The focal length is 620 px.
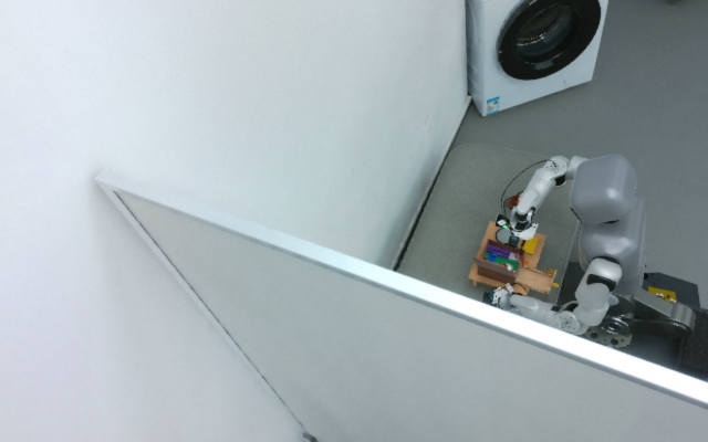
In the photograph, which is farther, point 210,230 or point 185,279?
point 185,279

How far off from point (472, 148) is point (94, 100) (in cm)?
188.2

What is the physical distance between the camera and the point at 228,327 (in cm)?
141.7

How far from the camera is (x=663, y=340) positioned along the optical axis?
2252mm

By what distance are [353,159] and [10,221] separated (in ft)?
4.036

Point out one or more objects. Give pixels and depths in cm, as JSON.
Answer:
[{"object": "case", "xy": [498, 265], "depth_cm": 197.6}, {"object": "lap desk", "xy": [539, 246], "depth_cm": 218.8}, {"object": "washing machine door", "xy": [562, 28], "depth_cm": 274.3}]

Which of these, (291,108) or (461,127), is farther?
(461,127)

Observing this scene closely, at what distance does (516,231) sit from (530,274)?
0.691ft

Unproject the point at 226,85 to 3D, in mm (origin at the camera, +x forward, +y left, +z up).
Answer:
(1286, 264, 280)

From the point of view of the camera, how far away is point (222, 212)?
2.992 ft

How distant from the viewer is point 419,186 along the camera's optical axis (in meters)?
2.790

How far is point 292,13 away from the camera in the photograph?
1.447 metres

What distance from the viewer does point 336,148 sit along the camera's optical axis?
6.130 ft

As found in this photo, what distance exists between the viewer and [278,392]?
179.2 cm

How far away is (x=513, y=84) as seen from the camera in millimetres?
2985

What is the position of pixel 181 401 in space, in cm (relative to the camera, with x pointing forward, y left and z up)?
(144.6, 39.9, -42.0)

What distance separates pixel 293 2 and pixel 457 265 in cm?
120.2

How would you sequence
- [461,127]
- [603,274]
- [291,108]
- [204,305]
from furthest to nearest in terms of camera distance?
[461,127]
[603,274]
[291,108]
[204,305]
